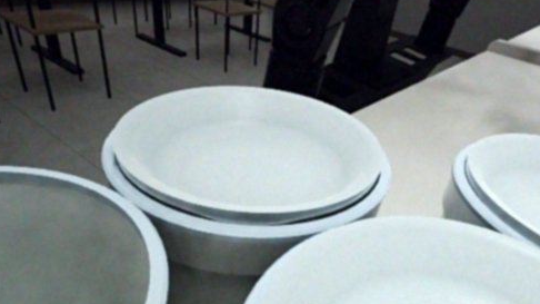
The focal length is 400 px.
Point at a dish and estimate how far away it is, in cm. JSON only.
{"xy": [206, 172], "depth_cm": 15.8}
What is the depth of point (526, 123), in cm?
61.3
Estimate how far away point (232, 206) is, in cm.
11.6
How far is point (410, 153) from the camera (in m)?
0.475
